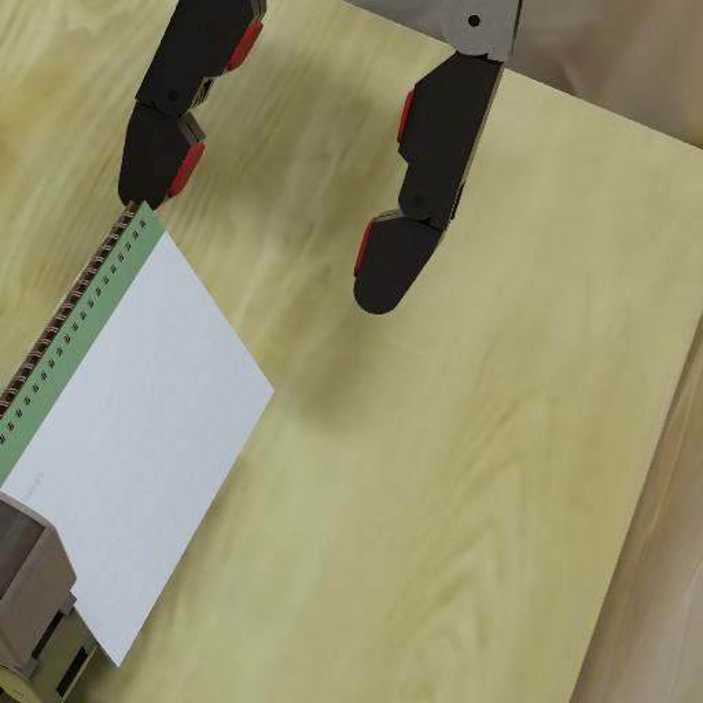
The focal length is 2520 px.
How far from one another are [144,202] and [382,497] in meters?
0.23

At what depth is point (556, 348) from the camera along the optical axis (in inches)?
58.08

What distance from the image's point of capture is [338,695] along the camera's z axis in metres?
1.30

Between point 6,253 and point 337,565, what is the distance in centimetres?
26.5

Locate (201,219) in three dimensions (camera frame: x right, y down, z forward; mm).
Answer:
(-88, -78, 1474)

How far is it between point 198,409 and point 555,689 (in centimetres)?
24.6

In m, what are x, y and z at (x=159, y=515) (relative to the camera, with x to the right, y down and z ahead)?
(-0.094, 0.080, 1.233)

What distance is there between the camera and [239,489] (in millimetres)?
1364

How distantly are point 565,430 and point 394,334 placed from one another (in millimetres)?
112

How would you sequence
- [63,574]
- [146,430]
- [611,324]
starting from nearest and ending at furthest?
[63,574] → [146,430] → [611,324]

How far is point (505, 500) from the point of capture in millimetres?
1399

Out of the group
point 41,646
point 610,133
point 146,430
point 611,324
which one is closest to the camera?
point 41,646

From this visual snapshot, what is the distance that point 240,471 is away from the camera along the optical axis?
137.1 centimetres

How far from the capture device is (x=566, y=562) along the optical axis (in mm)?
1383

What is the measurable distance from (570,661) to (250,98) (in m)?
0.42

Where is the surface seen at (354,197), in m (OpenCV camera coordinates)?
(0.002, -0.093, 1.512)

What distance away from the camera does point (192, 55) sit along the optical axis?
1.28 m

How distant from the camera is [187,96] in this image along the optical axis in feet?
4.23

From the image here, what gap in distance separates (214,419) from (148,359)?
0.06 metres

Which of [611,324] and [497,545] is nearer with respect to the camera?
[497,545]

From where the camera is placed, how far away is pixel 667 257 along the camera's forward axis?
153.9cm

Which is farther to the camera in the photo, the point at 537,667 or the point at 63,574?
the point at 537,667

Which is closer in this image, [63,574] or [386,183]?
[63,574]
